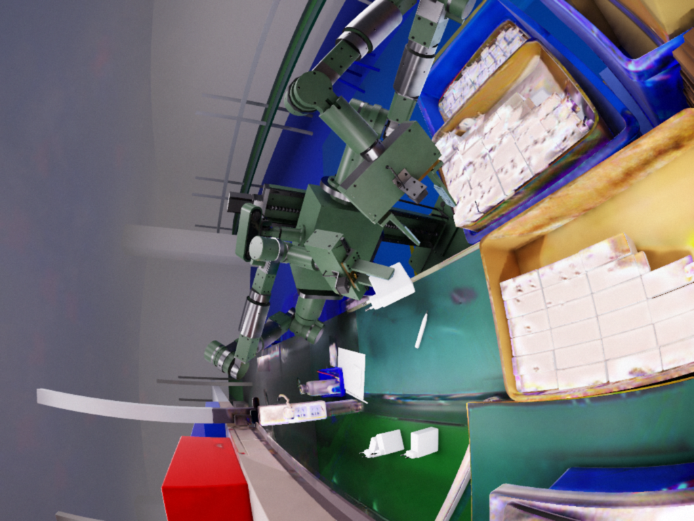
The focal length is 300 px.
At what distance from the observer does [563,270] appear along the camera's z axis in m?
0.32

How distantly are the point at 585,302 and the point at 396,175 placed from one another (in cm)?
31.3

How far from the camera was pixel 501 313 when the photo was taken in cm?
41.5

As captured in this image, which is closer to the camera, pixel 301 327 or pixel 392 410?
pixel 392 410

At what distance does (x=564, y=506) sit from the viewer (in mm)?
164

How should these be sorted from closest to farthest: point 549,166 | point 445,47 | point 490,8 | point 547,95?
point 549,166, point 547,95, point 490,8, point 445,47

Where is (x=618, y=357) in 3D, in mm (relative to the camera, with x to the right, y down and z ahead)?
(329, 117, 247)

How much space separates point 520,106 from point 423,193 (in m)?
0.30

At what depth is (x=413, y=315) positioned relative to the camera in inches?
28.84

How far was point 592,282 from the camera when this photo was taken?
0.936 ft

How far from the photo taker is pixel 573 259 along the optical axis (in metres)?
0.31

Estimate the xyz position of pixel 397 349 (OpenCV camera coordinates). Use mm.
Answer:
(135, 238, 775)

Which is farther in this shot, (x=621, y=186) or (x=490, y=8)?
(x=490, y=8)

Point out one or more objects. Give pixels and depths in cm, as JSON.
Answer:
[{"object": "white paper sheet", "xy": [357, 358], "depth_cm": 96.2}, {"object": "white block", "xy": [575, 268], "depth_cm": 30.9}]

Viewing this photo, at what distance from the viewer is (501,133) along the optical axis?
50.7 cm

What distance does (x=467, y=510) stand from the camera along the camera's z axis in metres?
0.45

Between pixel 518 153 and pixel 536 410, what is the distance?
1.444 feet

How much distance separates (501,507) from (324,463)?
1128 mm
